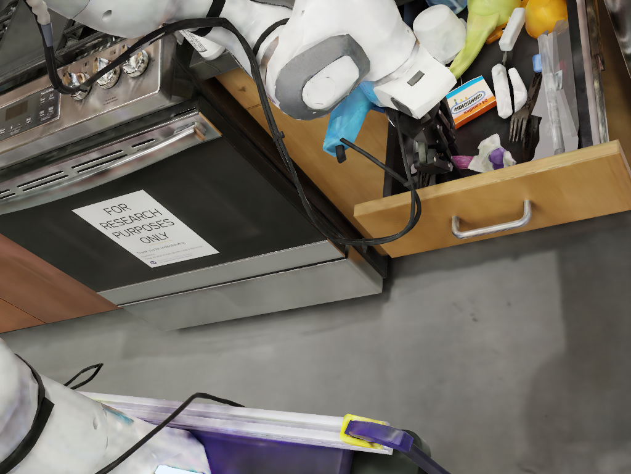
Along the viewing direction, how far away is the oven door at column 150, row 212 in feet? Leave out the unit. 5.4
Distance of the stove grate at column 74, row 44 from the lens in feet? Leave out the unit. 4.6
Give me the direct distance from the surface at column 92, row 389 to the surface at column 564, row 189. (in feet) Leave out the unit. 6.0
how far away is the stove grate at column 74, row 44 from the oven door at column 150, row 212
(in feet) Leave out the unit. 1.4
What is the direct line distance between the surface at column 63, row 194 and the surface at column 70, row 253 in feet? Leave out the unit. 1.3
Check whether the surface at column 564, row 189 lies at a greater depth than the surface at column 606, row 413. no
